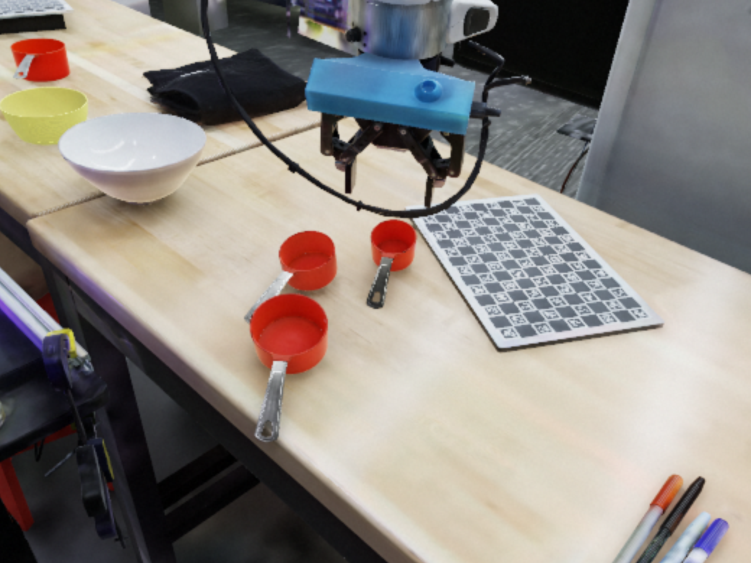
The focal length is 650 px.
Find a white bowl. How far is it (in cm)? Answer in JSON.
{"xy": [110, 156], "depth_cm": 86.4}
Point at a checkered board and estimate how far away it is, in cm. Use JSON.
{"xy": [38, 16], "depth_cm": 133.5}
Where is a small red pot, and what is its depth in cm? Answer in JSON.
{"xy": [397, 241], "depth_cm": 78.5}
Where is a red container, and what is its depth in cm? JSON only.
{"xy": [286, 348], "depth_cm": 63.5}
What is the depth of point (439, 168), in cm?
66.2
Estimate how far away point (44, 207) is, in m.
0.826
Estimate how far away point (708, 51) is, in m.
0.864
